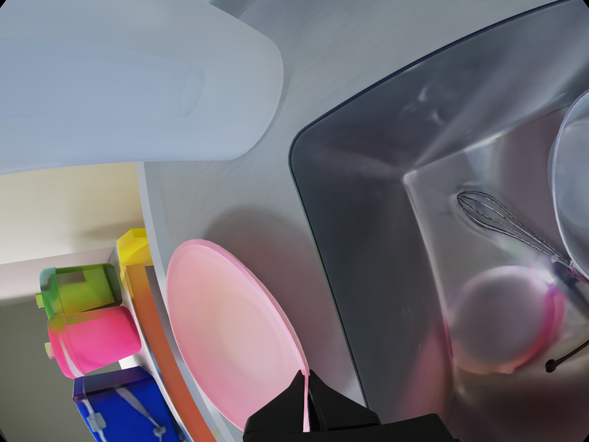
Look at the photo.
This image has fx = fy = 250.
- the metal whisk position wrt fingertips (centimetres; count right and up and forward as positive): 40.2, 2.6, 6.4
